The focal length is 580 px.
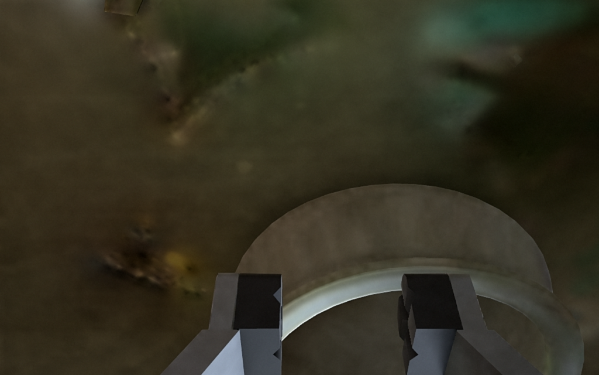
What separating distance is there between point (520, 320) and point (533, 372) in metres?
0.144

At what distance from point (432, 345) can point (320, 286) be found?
0.203ft

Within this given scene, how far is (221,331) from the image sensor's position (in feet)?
0.382

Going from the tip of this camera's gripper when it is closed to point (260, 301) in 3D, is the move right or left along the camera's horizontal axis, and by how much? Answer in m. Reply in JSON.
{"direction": "left", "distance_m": 0.018}

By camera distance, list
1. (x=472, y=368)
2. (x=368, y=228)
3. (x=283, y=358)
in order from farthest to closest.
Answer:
(x=283, y=358) > (x=368, y=228) > (x=472, y=368)

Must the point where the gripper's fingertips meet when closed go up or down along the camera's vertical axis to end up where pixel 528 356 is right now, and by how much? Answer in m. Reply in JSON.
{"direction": "down", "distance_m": 0.044}

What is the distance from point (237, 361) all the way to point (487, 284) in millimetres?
92

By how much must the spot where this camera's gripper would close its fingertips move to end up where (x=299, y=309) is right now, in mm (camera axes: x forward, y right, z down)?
(48, -10, 15)

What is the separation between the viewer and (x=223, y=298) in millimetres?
123

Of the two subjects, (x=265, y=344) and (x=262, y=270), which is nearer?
(x=265, y=344)

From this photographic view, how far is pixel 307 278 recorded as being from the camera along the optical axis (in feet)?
0.631

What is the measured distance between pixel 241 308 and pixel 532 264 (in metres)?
0.126

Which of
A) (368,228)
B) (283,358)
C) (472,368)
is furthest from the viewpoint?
(283,358)

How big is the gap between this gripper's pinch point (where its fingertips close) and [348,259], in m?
0.052

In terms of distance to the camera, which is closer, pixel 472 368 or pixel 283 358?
pixel 472 368

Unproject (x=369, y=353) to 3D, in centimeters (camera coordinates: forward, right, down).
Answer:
(27.4, 3.3, 7.8)

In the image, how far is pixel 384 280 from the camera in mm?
179

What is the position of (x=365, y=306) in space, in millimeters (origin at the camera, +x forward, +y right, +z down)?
(265, 30, 54)

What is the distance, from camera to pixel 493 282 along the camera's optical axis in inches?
7.03

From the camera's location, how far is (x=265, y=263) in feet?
0.686

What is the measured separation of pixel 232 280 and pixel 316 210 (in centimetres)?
8.5

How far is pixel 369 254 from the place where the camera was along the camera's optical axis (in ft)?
0.617

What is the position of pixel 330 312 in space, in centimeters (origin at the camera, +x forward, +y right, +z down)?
(26.4, 1.4, 5.7)

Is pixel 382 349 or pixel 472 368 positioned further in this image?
pixel 382 349

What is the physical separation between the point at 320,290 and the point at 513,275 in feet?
0.195

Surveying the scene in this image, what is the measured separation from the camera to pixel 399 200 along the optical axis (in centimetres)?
20.4

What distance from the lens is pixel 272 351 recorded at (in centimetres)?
12.2
